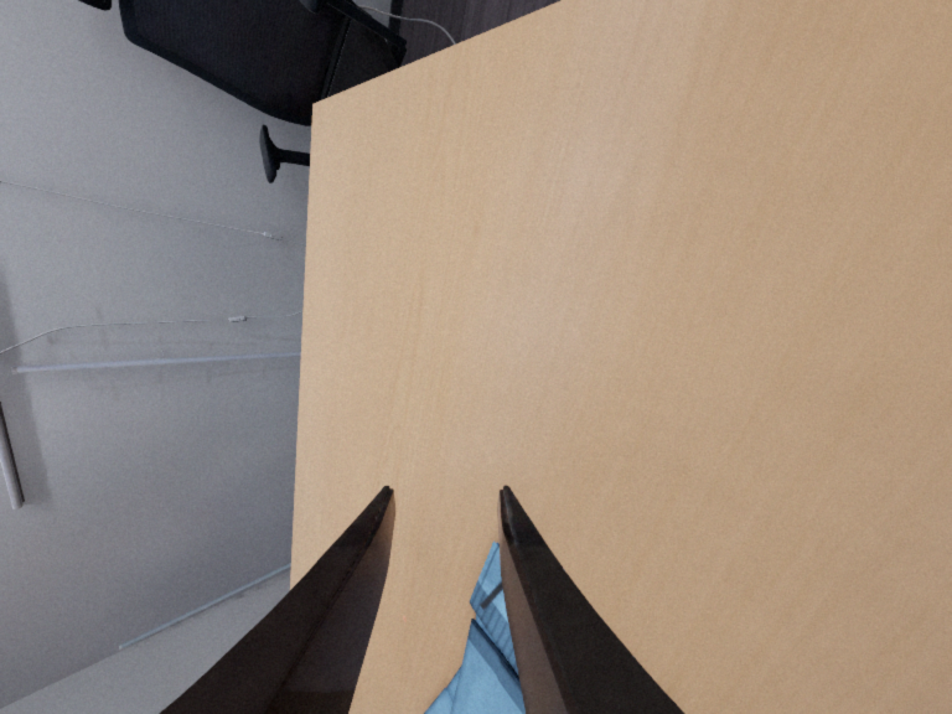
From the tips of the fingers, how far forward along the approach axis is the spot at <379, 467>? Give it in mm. 284 mm
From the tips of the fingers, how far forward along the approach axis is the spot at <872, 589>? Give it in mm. 10 mm
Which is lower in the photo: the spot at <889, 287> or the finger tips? the finger tips
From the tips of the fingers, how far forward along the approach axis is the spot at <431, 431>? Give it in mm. 224 mm
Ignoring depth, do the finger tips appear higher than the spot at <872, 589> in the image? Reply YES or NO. YES
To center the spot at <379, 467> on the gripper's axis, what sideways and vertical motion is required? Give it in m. left 0.122 m / down 0.238 m
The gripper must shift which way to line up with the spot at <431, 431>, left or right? left
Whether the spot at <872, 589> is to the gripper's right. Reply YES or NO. YES
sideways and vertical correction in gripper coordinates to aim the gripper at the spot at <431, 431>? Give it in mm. left 37 mm / down 134 mm
